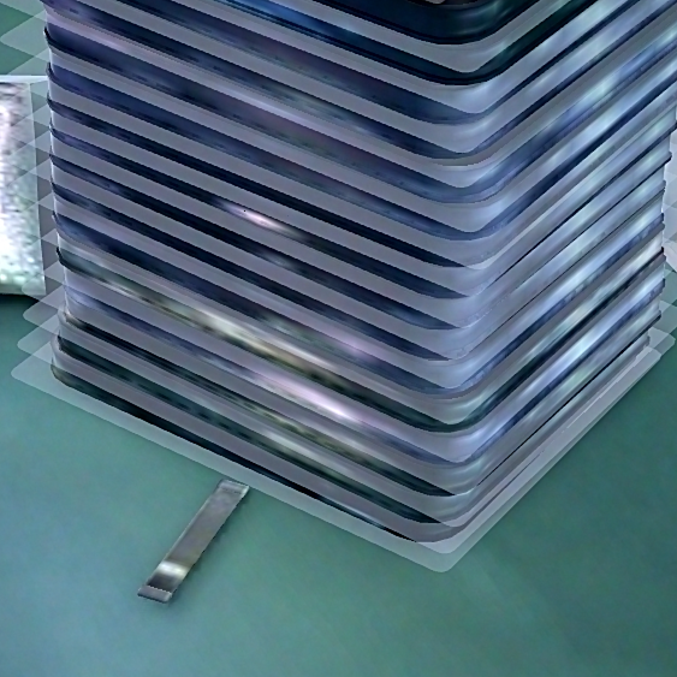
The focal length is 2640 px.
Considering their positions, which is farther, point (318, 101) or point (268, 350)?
point (268, 350)

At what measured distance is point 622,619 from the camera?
1.921ft

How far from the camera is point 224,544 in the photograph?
23.90 inches

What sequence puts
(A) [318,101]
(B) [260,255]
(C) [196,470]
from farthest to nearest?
1. (C) [196,470]
2. (B) [260,255]
3. (A) [318,101]

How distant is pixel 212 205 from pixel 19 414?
0.296 feet

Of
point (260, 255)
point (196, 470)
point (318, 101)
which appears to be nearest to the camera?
point (318, 101)

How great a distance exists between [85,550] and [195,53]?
11.9 centimetres

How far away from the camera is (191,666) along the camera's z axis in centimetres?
57.5

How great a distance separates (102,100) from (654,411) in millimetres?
158

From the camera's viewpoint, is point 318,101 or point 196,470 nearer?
point 318,101

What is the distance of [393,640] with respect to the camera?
581 millimetres

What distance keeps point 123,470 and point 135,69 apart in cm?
10.3

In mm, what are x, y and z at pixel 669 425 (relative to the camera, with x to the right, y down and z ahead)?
(80, 21, 640)

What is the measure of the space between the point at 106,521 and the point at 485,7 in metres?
0.165

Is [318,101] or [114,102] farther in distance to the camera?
[114,102]

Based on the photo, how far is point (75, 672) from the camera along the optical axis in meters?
0.574

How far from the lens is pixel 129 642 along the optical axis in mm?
581

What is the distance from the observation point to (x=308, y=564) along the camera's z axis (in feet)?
1.972

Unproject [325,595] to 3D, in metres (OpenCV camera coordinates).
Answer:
(-0.003, 0.058, 0.593)

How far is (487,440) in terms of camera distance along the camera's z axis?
0.590 m

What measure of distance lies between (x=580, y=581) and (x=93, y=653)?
0.111m

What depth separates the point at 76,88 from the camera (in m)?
0.593

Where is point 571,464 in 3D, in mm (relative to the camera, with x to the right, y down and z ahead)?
(56, 30, 629)
